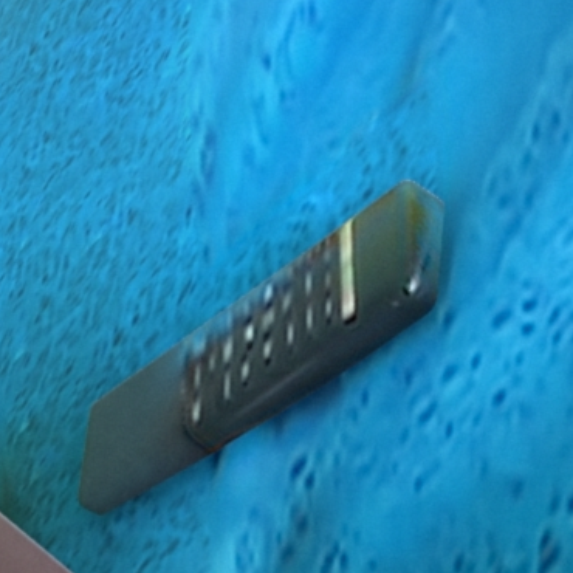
estimated depth of point (316, 267) ... 52.8 cm
point (437, 242) z-depth ... 50.3 cm
d(point (290, 310), the black remote control seen at (171, 395)) ... 6.1 cm
the black remote control seen at (171, 395) z distance from camera ... 57.0 cm
point (264, 360) camera range ... 53.1 cm
point (239, 369) range from camera ... 54.1 cm
